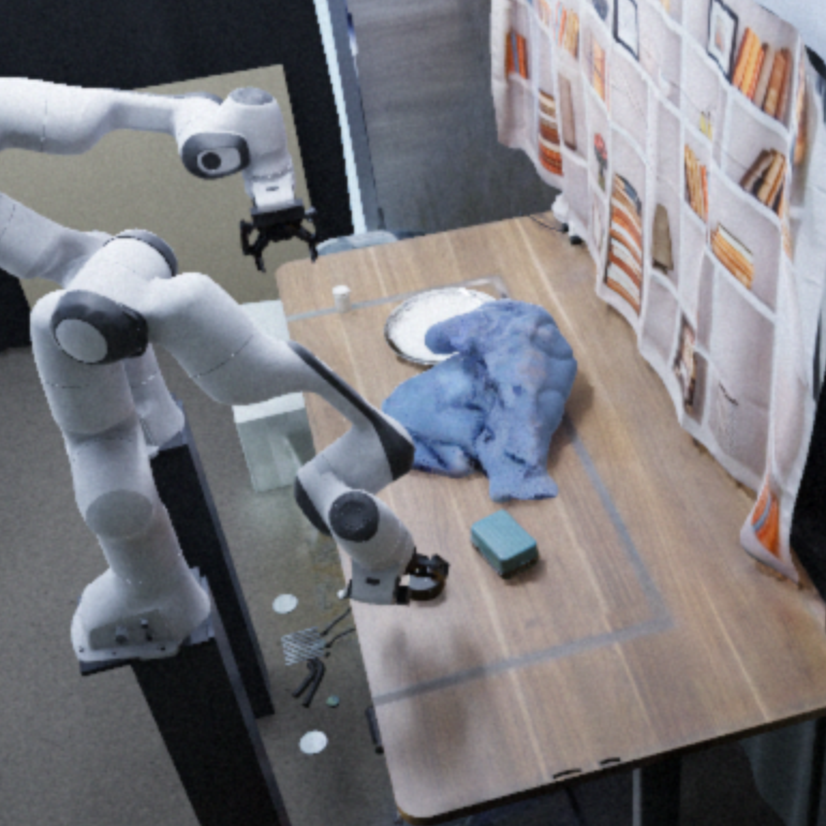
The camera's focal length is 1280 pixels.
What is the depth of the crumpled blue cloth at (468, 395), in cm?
249.9
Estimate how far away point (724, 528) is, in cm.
220.7
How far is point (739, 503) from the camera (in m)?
2.25
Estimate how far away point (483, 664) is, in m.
2.02
